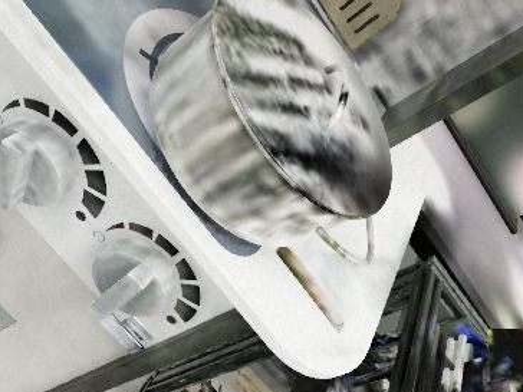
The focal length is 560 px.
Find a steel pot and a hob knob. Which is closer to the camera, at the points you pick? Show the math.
Steel pot: pixel (198, 132), depth ≈ 22.3 cm
Hob knob: pixel (124, 263), depth ≈ 26.9 cm
Compare the depths: 22.3 < 26.9
Answer: steel pot
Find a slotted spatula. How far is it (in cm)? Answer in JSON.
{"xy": [352, 38], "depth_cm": 43.5}
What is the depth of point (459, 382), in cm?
50.6
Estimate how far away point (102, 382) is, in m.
0.343
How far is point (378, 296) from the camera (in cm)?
34.8
